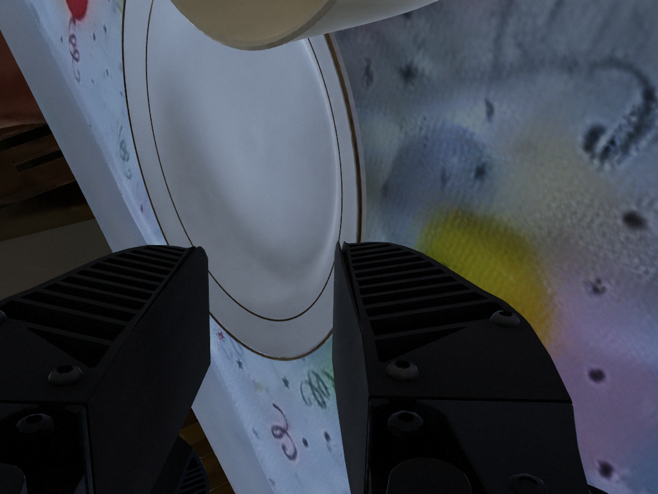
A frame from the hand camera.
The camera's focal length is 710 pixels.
Distance of the point at (39, 154) from the lens? I need it in inches. Just the number. Answer: 36.2
Who is nearer to the camera, the point at (455, 471) or the point at (237, 112)? Answer: point at (455, 471)
So how far away from us is the point at (161, 83) in this picture? I need it in inches. Just the number. Answer: 10.9
The point at (194, 480) — depth? I need it in inches. Just the number. Answer: 10.1
Work out how far the point at (455, 471) is from the point at (556, 373). I need it in inches. Just the number. Answer: 1.0
How far off is the point at (556, 373) from whoever took this picture? I need it in inches. Just the number. Answer: 3.2
